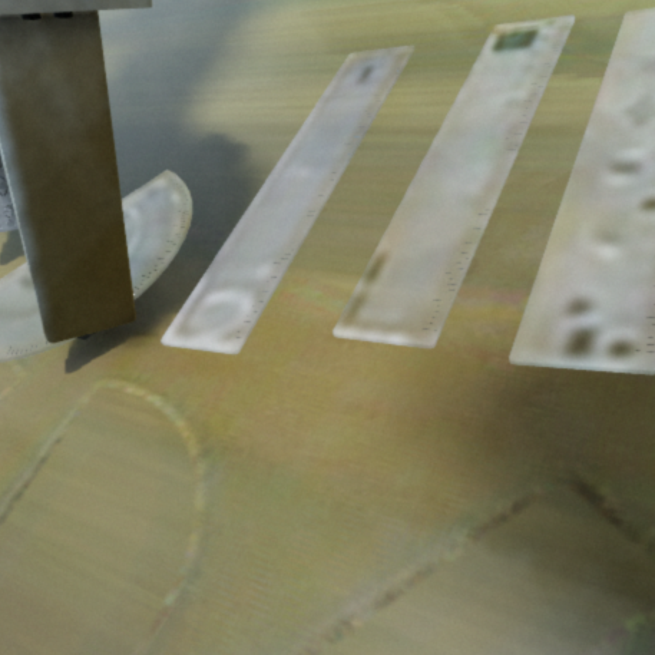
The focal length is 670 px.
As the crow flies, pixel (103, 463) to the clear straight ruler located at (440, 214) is 116 mm.
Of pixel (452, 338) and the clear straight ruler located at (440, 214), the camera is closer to pixel (452, 338).
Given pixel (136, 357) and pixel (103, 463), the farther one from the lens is pixel (136, 357).
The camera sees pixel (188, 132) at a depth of 289 mm.
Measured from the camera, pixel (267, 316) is 194 mm away.
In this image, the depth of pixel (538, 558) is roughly 123 mm.
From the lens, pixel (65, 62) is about 157 mm away.
